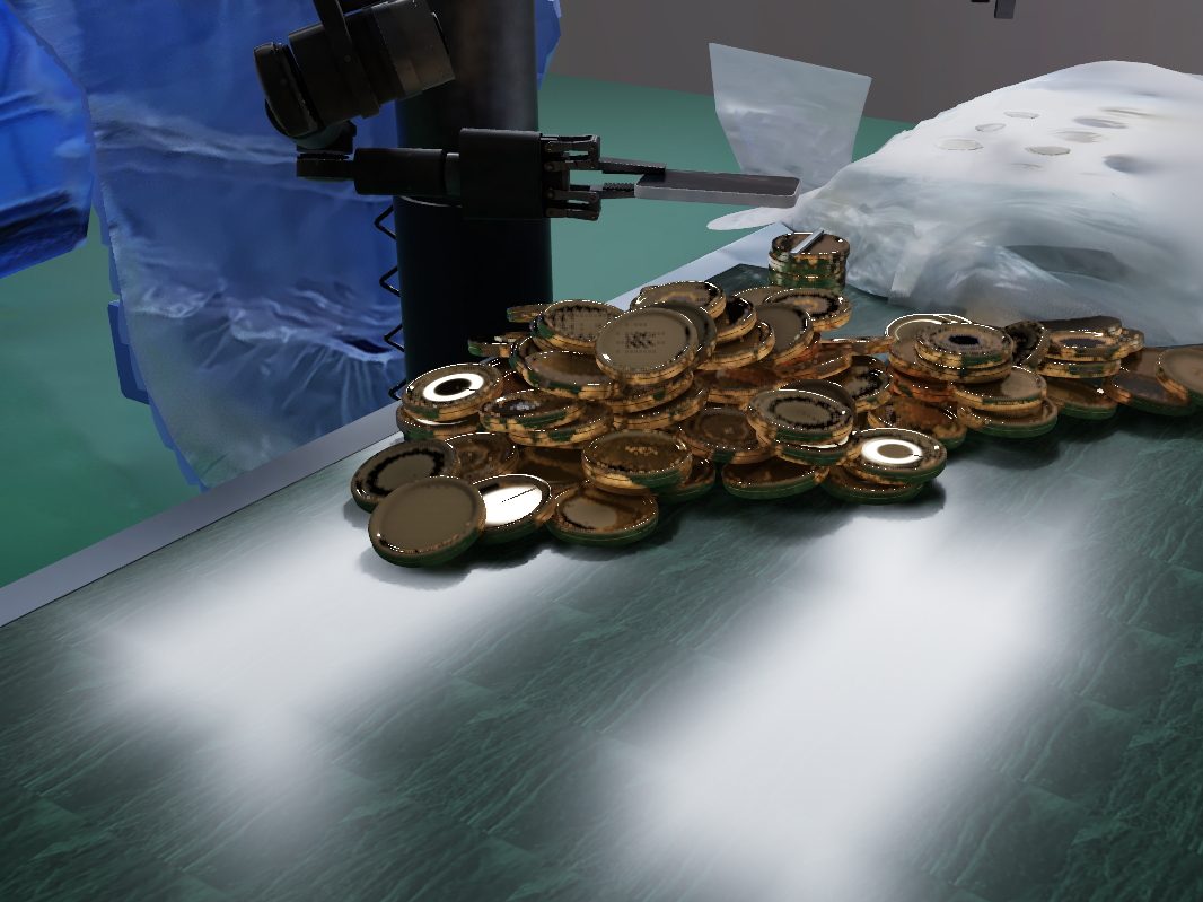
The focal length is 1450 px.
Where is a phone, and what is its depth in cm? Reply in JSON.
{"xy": [734, 193], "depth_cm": 141.8}
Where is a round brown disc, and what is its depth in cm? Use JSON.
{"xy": [1197, 373], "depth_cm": 113.6}
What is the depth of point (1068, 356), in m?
1.142
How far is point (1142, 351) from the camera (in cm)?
122.8
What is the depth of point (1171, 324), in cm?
127.5
